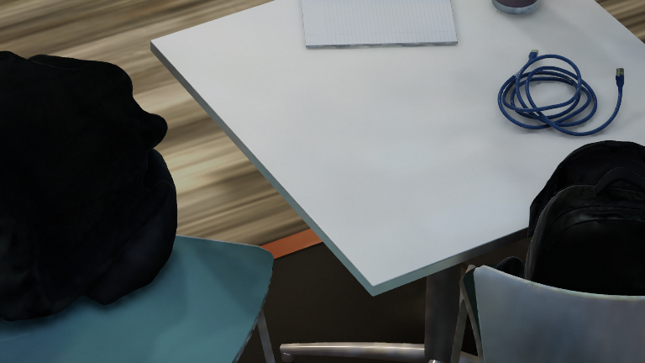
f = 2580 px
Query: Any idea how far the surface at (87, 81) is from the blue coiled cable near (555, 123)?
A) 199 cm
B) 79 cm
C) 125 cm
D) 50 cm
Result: B
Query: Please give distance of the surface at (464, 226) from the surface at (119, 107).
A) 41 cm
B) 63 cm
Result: B
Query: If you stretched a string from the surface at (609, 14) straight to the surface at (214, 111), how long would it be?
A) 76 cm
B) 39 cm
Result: A
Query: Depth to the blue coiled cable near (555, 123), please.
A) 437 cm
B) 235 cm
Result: A
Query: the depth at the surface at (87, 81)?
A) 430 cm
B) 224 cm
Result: A
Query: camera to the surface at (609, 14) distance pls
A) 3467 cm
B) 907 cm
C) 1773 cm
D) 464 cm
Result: D
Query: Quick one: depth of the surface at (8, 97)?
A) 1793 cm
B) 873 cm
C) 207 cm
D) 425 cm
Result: D
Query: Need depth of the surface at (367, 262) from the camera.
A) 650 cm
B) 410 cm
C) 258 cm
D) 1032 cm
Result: B
